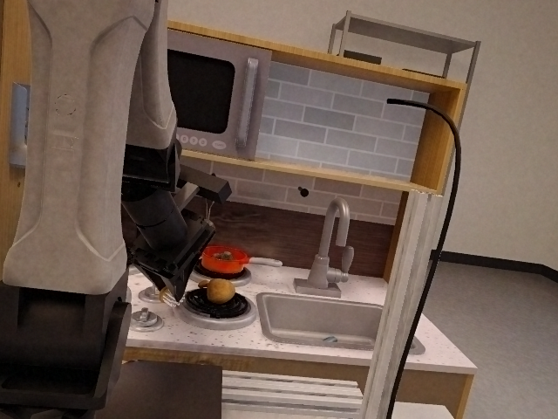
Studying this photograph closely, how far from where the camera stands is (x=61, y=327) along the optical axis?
10.81 inches

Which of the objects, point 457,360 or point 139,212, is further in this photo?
point 457,360

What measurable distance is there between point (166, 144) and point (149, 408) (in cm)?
25.6

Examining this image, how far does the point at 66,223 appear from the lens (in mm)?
262

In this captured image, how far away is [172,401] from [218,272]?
401 mm

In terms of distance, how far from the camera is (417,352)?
25.77 inches

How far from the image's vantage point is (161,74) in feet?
1.288

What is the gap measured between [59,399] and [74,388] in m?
0.016

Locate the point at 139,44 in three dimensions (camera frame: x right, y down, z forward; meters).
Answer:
(-0.093, -0.110, 0.285)

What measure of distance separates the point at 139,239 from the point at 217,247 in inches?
11.71

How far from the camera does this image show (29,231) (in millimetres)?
262

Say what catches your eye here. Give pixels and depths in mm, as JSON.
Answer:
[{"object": "tap spout", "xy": [343, 222], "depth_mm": 759}, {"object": "sink basin", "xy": [363, 320], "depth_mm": 816}, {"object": "orange pot", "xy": [230, 269], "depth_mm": 810}, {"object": "stove knob", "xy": [150, 318], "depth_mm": 607}, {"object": "drumstick", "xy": [220, 293], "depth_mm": 671}]

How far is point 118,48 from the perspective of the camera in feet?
0.816

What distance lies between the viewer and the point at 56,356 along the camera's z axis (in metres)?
0.278

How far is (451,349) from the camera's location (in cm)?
69.1

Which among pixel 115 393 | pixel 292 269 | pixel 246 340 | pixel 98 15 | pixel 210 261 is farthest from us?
pixel 292 269

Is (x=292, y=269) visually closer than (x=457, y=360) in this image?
No

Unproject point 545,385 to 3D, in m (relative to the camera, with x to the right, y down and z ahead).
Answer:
(1.207, 0.796, 1.873)
